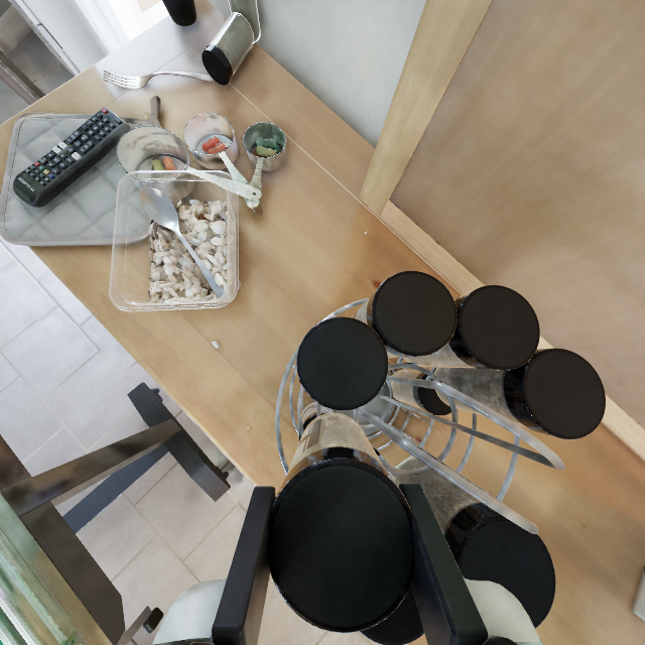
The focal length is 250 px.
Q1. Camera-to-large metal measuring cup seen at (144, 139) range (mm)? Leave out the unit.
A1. 351

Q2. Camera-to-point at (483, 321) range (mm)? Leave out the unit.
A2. 128

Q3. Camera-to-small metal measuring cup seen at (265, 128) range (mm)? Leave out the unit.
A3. 385

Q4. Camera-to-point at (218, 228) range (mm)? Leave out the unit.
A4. 331

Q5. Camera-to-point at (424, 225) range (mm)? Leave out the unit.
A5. 342

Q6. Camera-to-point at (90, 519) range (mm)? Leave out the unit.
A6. 934

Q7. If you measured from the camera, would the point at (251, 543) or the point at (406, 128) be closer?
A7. point at (251, 543)

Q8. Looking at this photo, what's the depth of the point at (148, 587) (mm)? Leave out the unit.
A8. 1034

